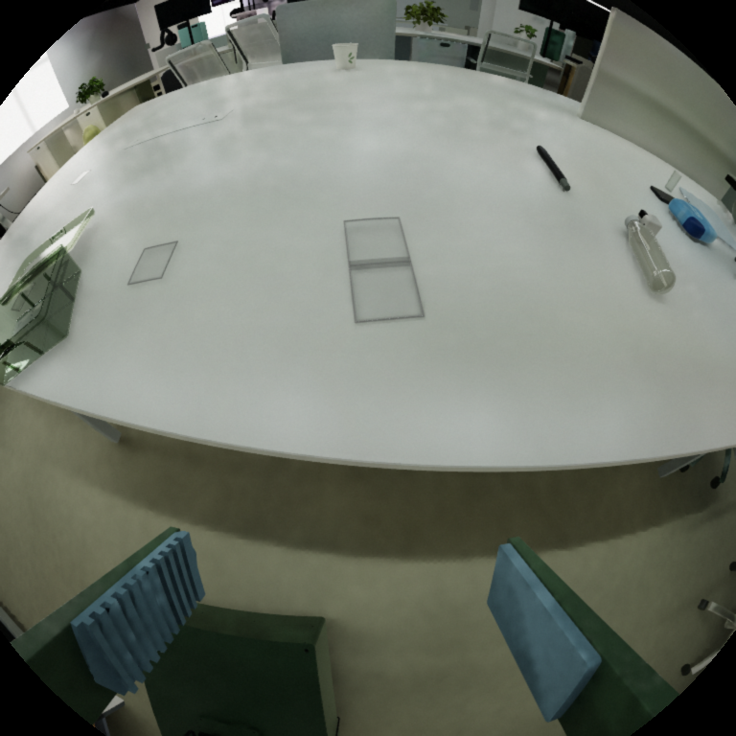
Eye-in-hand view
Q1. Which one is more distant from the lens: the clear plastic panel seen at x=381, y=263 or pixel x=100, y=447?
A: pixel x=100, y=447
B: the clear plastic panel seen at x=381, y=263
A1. A: pixel x=100, y=447

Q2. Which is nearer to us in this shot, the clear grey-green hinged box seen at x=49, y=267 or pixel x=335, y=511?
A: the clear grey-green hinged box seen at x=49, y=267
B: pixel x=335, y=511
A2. A: the clear grey-green hinged box seen at x=49, y=267

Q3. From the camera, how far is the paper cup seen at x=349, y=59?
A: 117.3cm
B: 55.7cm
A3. B: 55.7cm

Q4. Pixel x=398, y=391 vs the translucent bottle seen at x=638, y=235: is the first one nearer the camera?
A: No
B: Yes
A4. B: Yes

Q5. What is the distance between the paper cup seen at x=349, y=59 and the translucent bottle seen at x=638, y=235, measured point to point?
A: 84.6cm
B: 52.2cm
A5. A: 84.6cm

